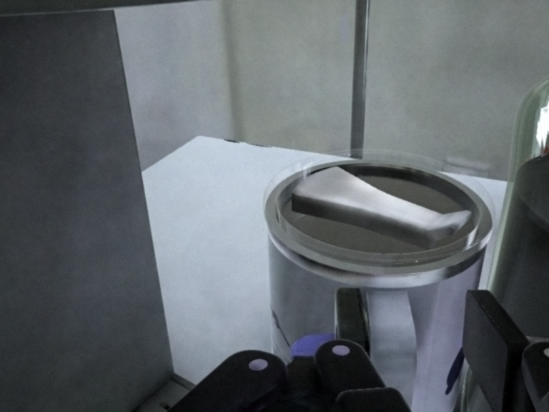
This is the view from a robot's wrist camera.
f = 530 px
Q: I'd like the distance from the camera to pixel [497, 24]. (in centimeters)
A: 73.8 cm.
Q: I'd like the distance from the camera to pixel [8, 245]. (in centimeters)
A: 15.3 cm.
Q: I'd like the distance from the camera to pixel [417, 325]. (in centimeters)
A: 18.6 cm.
Q: I'd like the distance from the camera to pixel [319, 410]. (in centimeters)
A: 11.5 cm.
Q: I'd like the distance from the camera to pixel [8, 69]. (in centimeters)
A: 14.0 cm.
